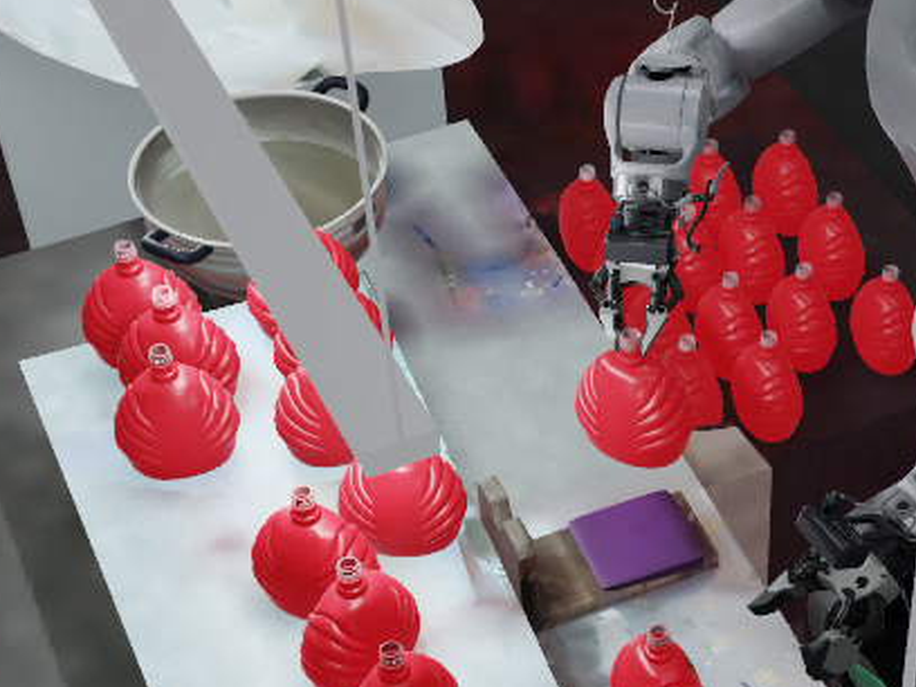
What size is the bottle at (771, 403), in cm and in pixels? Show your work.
Physical size ≈ 13.4 cm
Endpoints: (745, 350), (787, 435)
Size in the image = √((787 - 745)² + (435 - 350)²) = 95 px
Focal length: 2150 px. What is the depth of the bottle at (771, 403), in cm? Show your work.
Distance from the camera = focal length × physical size / size in the image = 2150 × 13.4 / 95 = 303.3 cm
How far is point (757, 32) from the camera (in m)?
2.45
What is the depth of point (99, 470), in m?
2.40
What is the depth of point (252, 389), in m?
2.49
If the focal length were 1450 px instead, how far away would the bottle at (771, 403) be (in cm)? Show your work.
Distance from the camera = focal length × physical size / size in the image = 1450 × 13.4 / 95 = 204.5 cm
